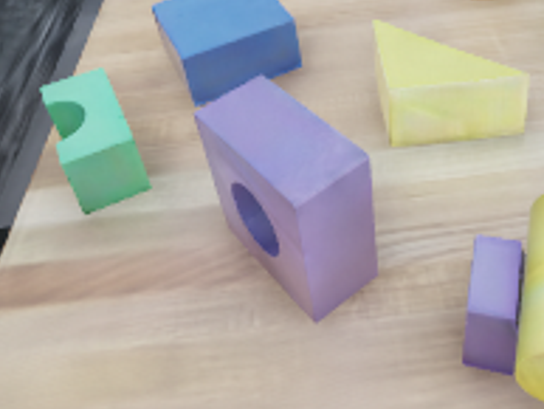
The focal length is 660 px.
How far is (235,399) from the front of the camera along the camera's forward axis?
0.911ft

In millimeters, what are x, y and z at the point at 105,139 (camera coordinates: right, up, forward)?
(-84, 36, 344)

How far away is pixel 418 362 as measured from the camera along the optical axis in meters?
0.273

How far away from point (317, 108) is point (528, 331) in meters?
0.207

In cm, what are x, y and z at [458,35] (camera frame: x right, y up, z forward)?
(12.7, 11.5, 42.0)

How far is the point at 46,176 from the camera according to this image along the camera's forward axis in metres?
0.391

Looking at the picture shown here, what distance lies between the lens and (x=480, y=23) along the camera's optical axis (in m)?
0.425

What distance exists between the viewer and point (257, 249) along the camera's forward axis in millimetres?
310

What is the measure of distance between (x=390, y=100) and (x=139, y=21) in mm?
246

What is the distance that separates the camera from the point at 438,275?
11.75 inches

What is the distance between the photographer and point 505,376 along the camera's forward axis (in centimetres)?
26.2

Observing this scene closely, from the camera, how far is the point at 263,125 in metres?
0.269

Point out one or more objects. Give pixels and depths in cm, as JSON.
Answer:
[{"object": "purple block", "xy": [317, 204], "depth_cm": 24.5}, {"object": "blue block", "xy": [224, 32], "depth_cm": 39.6}]
